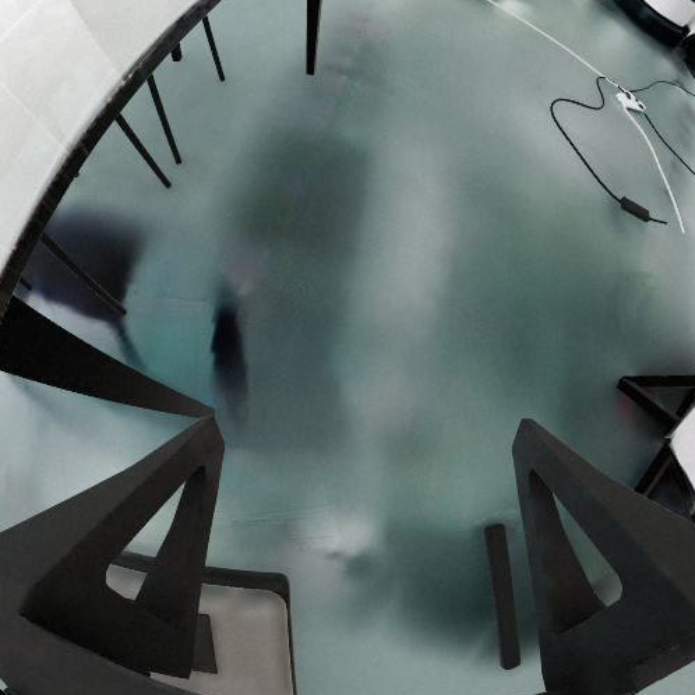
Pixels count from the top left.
The offset in depth of pixel (32,169) relative to pixel (574,571) is 37 millimeters.
The depth of pixel (85,145) is 123 millimeters.
The estimated depth of pixel (526,507) from the camera is 91 millimeters.
Pixel (221,610) is at a depth of 547 millimeters.
Looking through the camera, pixel (250,623) is about 546 millimeters away.
